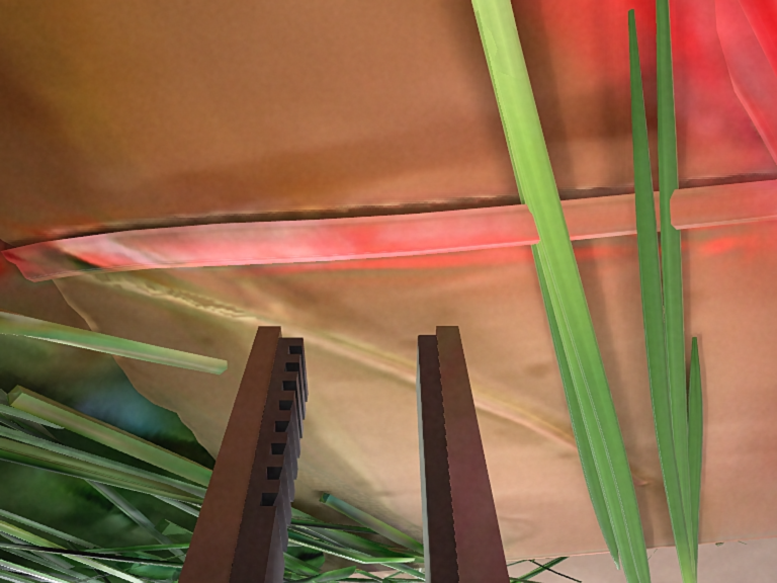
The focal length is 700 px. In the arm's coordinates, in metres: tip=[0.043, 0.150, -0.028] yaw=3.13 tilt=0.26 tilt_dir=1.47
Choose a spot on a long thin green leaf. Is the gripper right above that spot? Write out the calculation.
Long thin green leaf: at (685, 443)
Where the gripper would land: (370, 180)
Offset right in the image ≈ 0.098 m
Offset up in the image ≈ -0.106 m
Image right, in the arm's axes = (cos(yaw), sin(yaw)) = (cos(3.13), sin(3.13)) = (-1.000, 0.012)
Image up, in the arm's axes = (-sin(yaw), cos(yaw)) = (-0.012, -1.000)
Move = offset right × image right + offset up × image up = 0.098 × (-1.000, 0.012) + (-0.106) × (-0.012, -1.000) = (-0.097, 0.107) m
Goal = tip + move = (0.043, 0.150) + (-0.097, 0.107) = (-0.054, 0.257) m
Length of the move = √((-0.097)² + 0.107²) = 0.144 m
Lined up (within 0.02 m)? 0.144 ≥ 0.02, so no
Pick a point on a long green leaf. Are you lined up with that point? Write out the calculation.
Long green leaf: at (568, 286)
Where the gripper would land: (370, 180)
Offset right in the image ≈ 0.045 m
Offset up in the image ≈ -0.028 m
Image right, in the arm's axes = (cos(yaw), sin(yaw)) = (cos(3.13), sin(3.13)) = (-1.000, 0.012)
Image up, in the arm's axes = (-sin(yaw), cos(yaw)) = (-0.012, -1.000)
Move = offset right × image right + offset up × image up = 0.045 × (-1.000, 0.012) + (-0.028) × (-0.012, -1.000) = (-0.045, 0.029) m
Goal = tip + move = (0.043, 0.150) + (-0.045, 0.029) = (-0.002, 0.179) m
Length of the move = √((-0.045)² + 0.029²) = 0.054 m
Lined up (within 0.02 m)? 0.054 ≥ 0.02, so no
